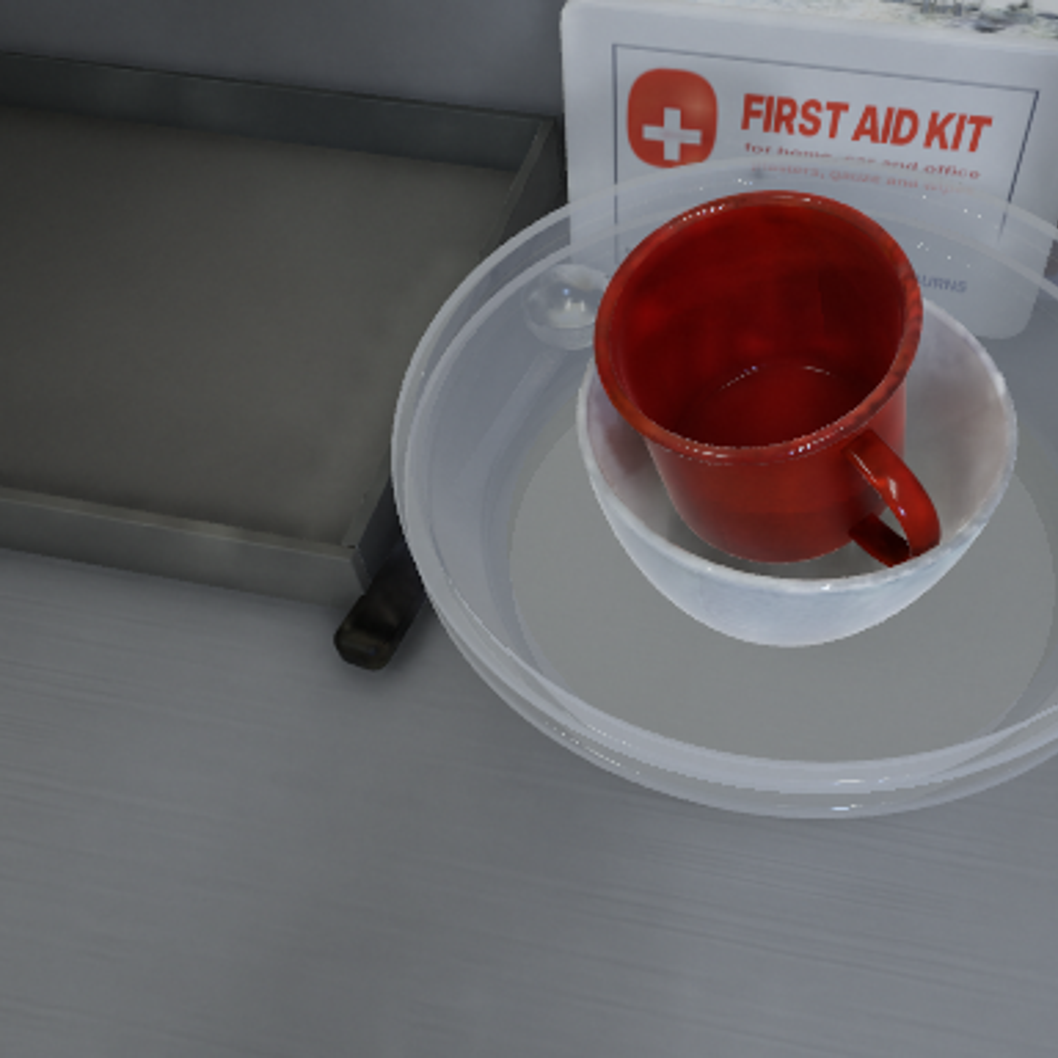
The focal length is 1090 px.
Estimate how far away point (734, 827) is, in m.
0.352
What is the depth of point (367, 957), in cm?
32.8
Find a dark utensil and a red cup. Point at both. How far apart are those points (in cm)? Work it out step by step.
Dark utensil: at (370, 646), depth ≈ 37.4 cm
Red cup: at (750, 362), depth ≈ 38.3 cm
Gap across the image ≈ 16.4 cm
Depth gap = 38.3 − 37.4 = 0.9 cm
Total distance = √(gap across the image² + depth gap²) = √(16.4² + 0.9²) = 16.4 cm
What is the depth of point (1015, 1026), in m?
0.318
